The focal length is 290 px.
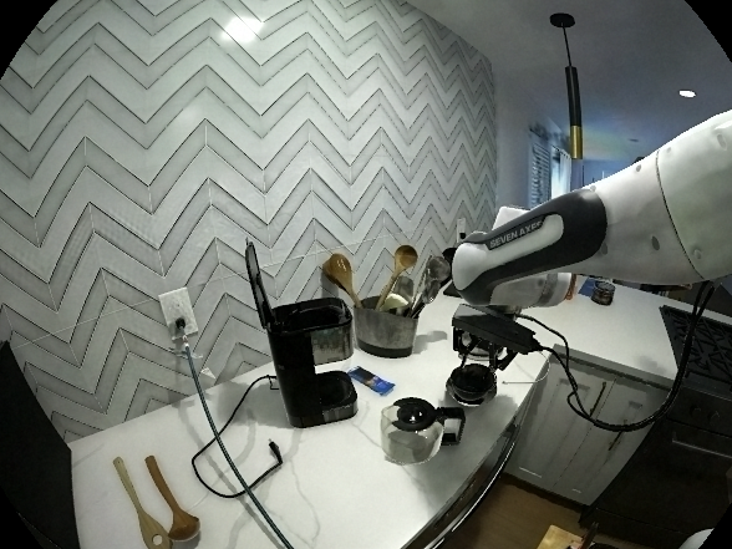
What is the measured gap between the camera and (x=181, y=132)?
0.524 meters

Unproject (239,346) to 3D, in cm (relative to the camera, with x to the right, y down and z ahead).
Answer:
(-35.7, 20.1, 75.0)

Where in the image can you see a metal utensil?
(440,270)

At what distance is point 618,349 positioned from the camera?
721mm

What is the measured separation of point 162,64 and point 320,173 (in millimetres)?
549

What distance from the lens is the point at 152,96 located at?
1.465ft

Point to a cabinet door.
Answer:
(596,453)

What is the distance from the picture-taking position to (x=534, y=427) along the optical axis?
3.107 feet

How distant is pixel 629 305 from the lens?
1.001 meters

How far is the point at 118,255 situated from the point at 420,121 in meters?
1.127

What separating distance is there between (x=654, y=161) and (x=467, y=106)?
1.451 meters

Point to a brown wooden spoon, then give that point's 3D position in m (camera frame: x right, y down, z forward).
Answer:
(178,532), at (-0.287, 0.385, 0.248)

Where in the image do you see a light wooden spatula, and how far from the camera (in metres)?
(147,520), 0.286 metres

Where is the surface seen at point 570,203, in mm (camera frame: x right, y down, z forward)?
(162, -58, 187)

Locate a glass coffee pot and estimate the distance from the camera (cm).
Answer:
(401, 428), 46.1 cm

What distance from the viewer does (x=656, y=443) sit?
1.659 ft

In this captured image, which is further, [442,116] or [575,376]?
[442,116]

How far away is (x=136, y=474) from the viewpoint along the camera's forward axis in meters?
0.382

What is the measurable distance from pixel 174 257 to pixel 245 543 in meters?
0.614

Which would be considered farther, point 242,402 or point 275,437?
point 242,402

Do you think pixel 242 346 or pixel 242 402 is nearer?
pixel 242 402

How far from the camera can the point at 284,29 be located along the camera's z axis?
0.602 meters
